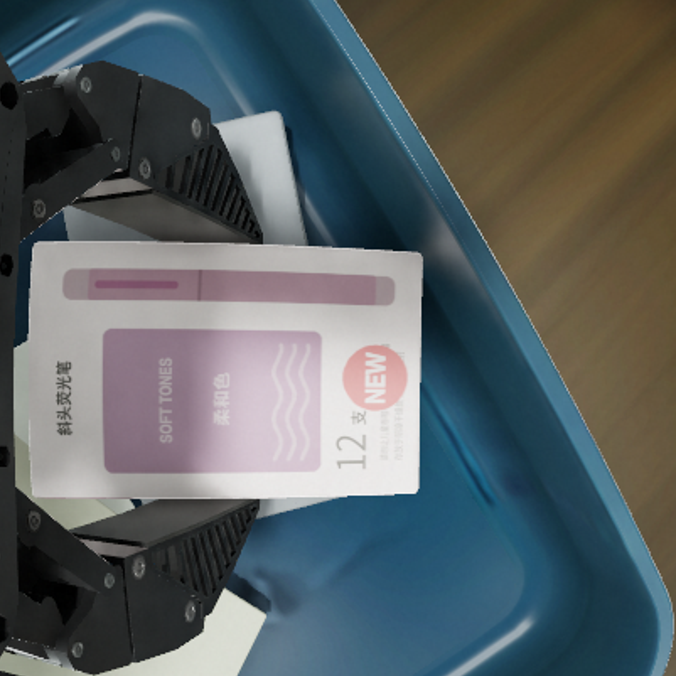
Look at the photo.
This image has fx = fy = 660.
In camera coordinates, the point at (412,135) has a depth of 17 cm.
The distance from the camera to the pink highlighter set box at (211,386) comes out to 19 cm.
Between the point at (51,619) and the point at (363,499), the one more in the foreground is the point at (51,619).
